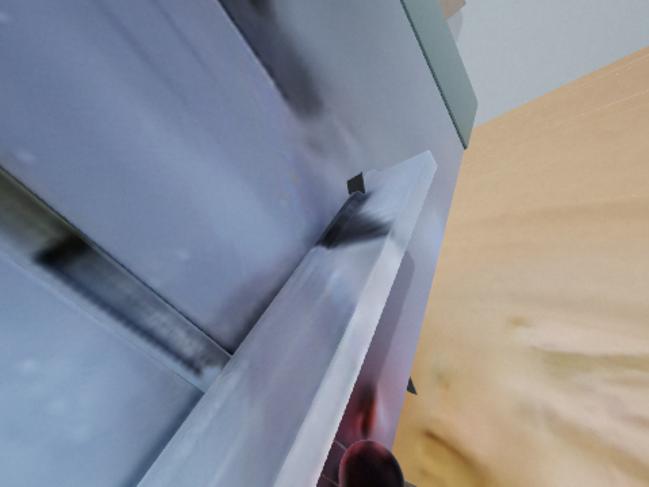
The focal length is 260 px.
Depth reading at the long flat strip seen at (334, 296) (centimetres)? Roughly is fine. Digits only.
9
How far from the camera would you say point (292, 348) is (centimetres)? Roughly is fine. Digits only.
8
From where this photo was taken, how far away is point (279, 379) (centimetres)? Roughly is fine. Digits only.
7
